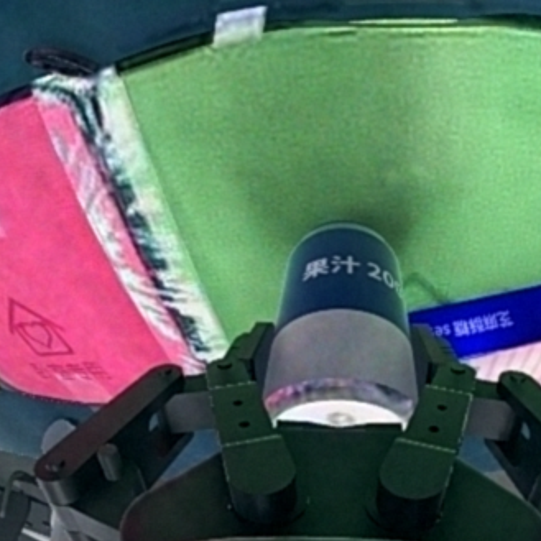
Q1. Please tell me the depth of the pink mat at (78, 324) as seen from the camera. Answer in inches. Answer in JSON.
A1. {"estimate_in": 10.4}

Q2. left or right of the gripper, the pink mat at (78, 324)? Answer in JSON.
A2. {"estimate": "left"}

